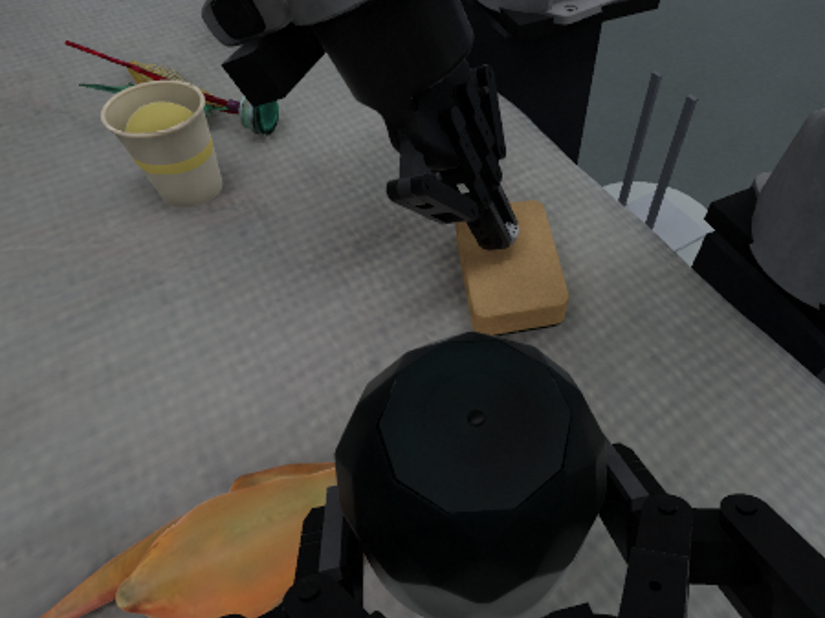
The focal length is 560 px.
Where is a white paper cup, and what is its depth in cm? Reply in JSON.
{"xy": [134, 98], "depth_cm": 43.7}
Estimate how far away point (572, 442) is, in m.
0.133
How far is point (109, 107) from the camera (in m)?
0.420
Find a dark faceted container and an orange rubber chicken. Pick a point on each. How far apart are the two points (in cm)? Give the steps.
Dark faceted container: pixel (424, 492), depth ≈ 12.4 cm
Orange rubber chicken: pixel (255, 560), depth ≈ 25.8 cm
Gap across the image ≈ 11.8 cm
Depth gap = 25.8 - 12.4 = 13.4 cm
Total distance = sqrt(gap across the image^2 + depth gap^2) = sqrt(11.8^2 + 13.4^2) = 17.9 cm
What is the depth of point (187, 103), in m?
0.450
